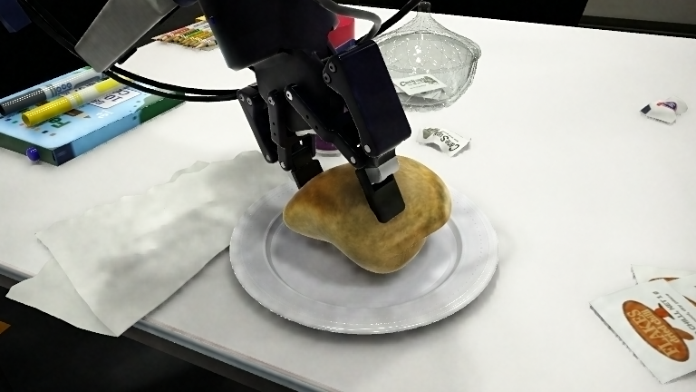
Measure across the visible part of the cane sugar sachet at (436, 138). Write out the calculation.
True size ≈ 4.8 cm
Edges: (417, 131), (462, 148)
Size in pixels = √((462 − 417)² + (148 − 131)²) = 48 px
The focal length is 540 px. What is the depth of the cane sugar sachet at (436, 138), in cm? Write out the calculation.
Depth = focal length × true size ÷ size in pixels = 540 × 4.8 ÷ 48 = 54.0 cm
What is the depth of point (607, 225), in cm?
41.0
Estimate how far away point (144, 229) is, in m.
0.41
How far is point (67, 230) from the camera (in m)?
0.41
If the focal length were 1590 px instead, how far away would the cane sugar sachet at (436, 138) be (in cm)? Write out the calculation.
Depth = focal length × true size ÷ size in pixels = 1590 × 4.8 ÷ 48 = 159.0 cm
